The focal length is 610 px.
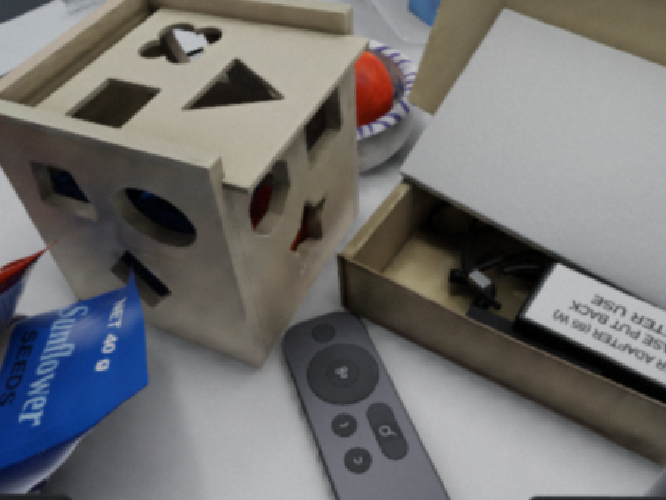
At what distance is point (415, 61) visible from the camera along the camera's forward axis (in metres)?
0.557

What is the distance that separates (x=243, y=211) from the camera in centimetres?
27.3

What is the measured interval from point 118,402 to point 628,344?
231 millimetres

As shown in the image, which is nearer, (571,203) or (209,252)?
(209,252)

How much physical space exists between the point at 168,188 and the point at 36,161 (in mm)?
82

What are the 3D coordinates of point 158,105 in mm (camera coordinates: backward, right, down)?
(-293, -84, -69)

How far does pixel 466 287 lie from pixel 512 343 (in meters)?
0.079

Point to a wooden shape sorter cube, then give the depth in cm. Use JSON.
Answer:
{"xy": [99, 83], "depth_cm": 31.1}

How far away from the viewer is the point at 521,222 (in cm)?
34.2

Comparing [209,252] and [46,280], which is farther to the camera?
[46,280]

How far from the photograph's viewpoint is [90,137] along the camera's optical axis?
259 mm

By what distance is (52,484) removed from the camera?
299 mm

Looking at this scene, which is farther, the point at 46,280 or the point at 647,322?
the point at 46,280

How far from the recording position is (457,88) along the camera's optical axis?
0.372 metres

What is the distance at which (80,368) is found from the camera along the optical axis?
0.752ft

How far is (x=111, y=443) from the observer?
31.3cm

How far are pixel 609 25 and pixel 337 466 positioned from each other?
28.6cm

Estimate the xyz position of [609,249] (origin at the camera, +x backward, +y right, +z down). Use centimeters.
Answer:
(-32.6, 14.3, 0.0)
